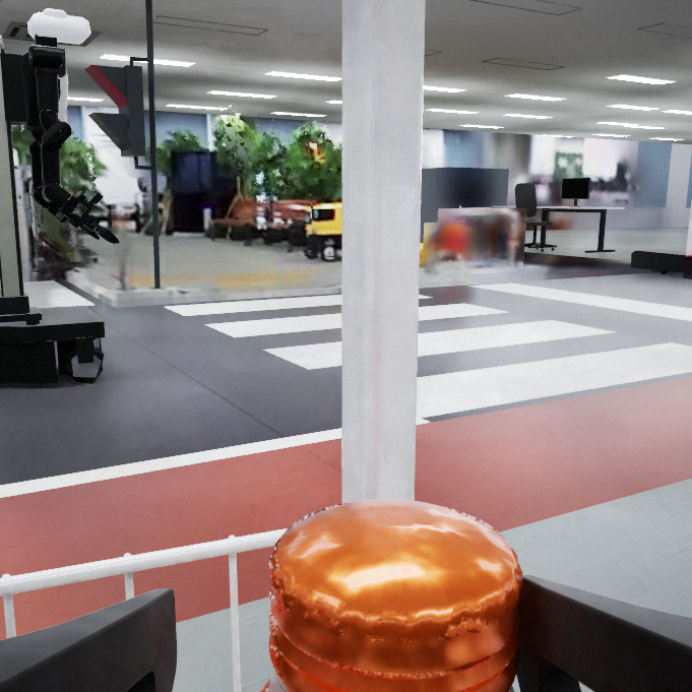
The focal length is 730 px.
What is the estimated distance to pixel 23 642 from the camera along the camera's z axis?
0.08 meters

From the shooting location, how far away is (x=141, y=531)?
5.983 ft

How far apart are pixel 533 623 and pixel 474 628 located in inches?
0.67

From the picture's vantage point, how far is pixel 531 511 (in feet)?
6.49

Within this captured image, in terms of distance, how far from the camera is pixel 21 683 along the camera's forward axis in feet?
0.21

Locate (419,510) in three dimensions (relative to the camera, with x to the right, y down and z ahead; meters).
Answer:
(0.012, 0.026, 0.116)

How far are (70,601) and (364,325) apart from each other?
60.68 inches

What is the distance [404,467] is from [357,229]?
63mm

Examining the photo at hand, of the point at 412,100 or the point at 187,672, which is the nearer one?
the point at 412,100

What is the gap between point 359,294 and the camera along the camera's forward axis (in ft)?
0.59

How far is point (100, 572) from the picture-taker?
161 millimetres

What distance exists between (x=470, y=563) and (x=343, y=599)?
1.9 centimetres

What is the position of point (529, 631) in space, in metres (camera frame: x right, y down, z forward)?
(0.028, 0.043, 0.110)

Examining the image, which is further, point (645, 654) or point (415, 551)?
point (415, 551)

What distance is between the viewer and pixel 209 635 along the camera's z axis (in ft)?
4.57

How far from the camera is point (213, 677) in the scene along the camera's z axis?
4.165 ft

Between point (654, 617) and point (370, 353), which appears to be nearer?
point (654, 617)

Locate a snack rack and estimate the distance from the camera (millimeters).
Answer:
(383, 89), 169 millimeters
